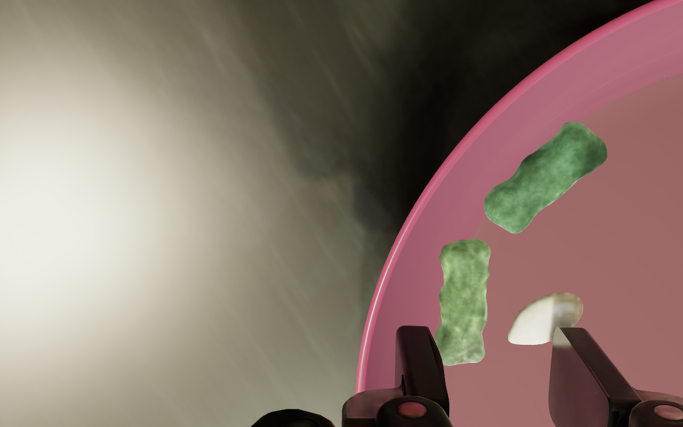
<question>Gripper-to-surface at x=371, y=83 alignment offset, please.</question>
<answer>Left: 28 mm and up: 65 mm</answer>
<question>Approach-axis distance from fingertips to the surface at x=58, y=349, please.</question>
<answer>11 mm</answer>
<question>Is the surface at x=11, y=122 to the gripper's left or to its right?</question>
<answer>Left</answer>
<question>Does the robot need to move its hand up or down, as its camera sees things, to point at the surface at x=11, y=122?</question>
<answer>Up</answer>
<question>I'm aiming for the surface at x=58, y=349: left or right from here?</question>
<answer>Left</answer>
